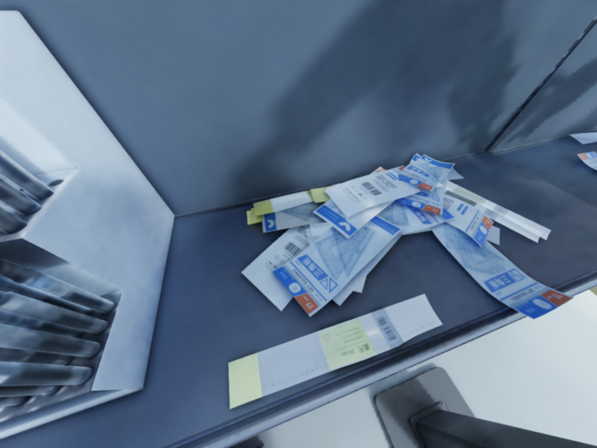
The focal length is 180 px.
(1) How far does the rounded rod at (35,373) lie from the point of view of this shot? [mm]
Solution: 114 mm
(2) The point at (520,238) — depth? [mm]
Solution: 301 mm
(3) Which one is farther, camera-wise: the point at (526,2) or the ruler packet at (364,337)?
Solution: the point at (526,2)
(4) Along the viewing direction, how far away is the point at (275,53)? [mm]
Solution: 220 mm
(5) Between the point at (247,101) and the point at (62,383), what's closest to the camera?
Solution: the point at (62,383)
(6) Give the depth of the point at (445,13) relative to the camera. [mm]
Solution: 239 mm
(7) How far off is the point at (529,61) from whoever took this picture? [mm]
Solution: 328 mm
